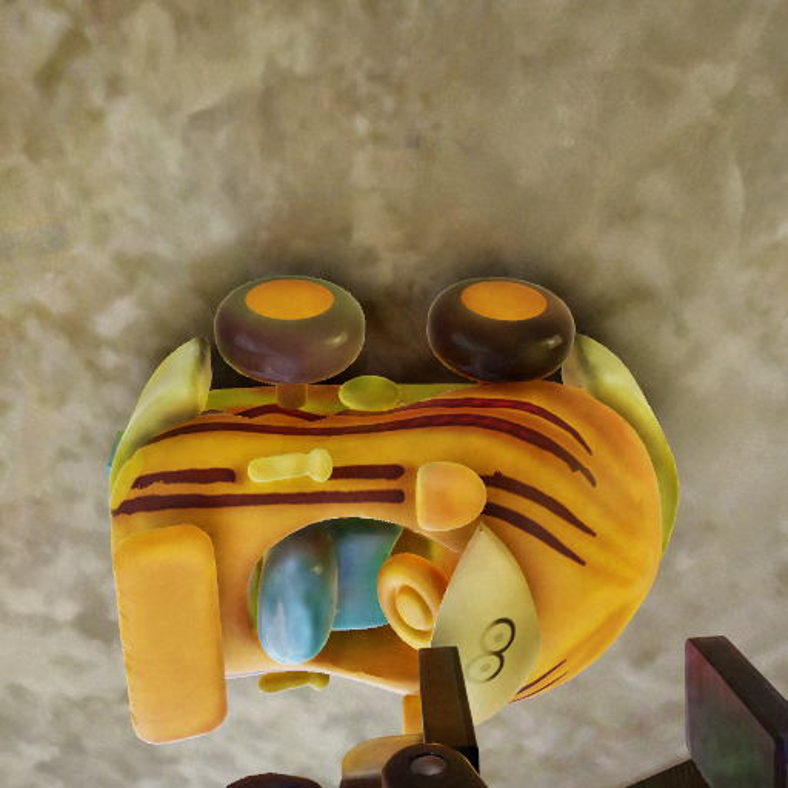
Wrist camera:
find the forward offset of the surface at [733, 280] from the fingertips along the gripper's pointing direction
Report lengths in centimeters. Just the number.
5.3
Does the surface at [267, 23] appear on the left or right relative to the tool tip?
left
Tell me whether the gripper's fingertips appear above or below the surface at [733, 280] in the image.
below
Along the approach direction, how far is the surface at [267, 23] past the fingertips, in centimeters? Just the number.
2.4
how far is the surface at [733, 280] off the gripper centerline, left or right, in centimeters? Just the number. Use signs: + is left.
-4.6
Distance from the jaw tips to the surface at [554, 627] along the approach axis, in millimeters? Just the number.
17
